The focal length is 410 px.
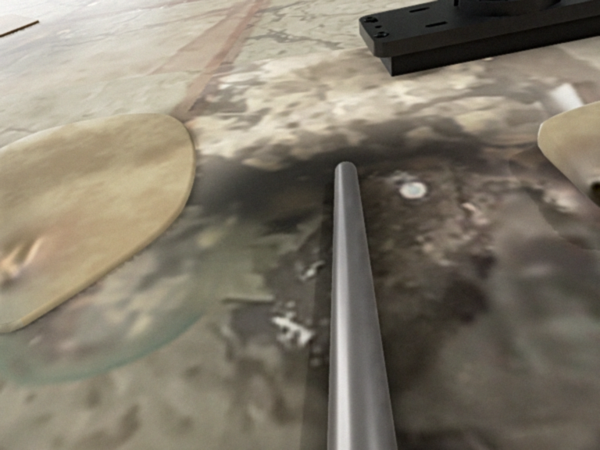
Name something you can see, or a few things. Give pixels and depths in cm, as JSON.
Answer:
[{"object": "metal pin", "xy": [360, 395], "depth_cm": 10.4}]

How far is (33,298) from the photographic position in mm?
174

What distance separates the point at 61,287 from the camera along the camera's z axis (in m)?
0.176

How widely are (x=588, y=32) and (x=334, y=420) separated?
31.0cm

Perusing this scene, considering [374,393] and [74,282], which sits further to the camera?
[74,282]

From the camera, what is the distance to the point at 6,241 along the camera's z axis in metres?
0.210

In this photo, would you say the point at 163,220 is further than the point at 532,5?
No

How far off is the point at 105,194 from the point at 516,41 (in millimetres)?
279

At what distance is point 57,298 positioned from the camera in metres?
0.172

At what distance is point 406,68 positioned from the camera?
283 mm

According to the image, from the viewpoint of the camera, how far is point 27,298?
0.174m

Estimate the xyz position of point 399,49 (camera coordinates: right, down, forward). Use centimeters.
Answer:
(6.6, -11.6, 27.2)

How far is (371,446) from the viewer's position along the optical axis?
9.5 cm

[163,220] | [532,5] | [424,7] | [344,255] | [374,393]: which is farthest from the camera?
[424,7]

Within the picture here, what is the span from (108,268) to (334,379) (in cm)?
12.0

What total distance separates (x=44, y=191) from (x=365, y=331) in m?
0.215

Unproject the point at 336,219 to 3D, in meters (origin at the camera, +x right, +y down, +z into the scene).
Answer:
(0.015, -0.002, 0.166)

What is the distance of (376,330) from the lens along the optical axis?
0.123m
